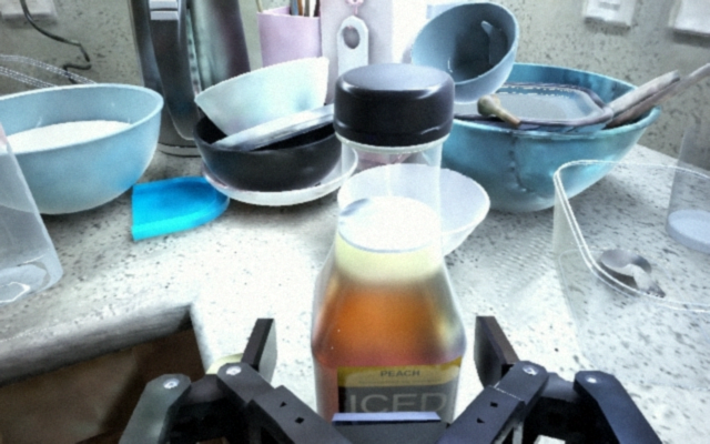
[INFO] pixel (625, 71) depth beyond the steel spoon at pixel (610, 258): 0.227 m.
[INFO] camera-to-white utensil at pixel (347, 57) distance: 0.528 m.
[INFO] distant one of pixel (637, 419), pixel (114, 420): Pixel (114, 420).
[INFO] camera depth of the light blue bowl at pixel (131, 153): 0.467 m.
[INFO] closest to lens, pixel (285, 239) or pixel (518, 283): Pixel (518, 283).
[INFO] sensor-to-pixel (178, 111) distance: 0.531 m.
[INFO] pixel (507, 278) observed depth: 0.401 m.
